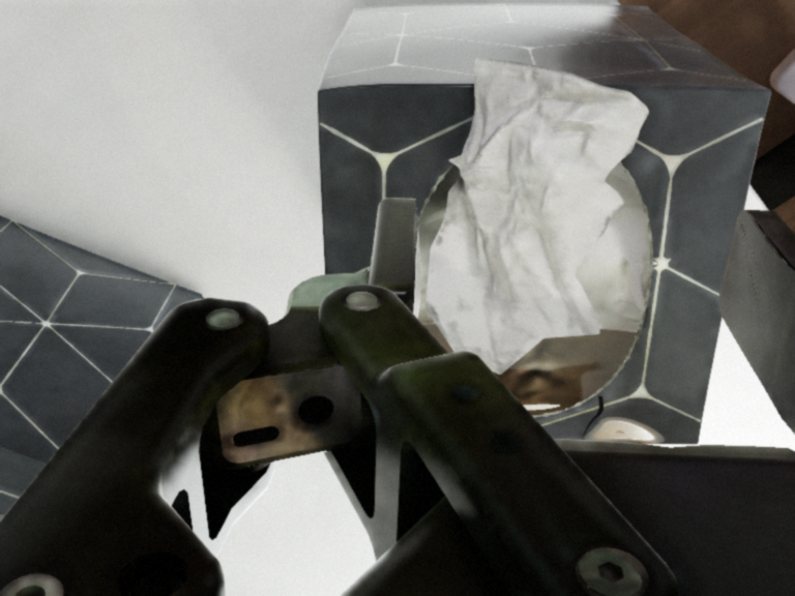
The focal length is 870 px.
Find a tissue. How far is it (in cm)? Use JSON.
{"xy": [546, 137], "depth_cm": 20.0}
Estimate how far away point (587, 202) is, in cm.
21.0
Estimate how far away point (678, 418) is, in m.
0.26
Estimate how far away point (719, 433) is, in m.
0.42
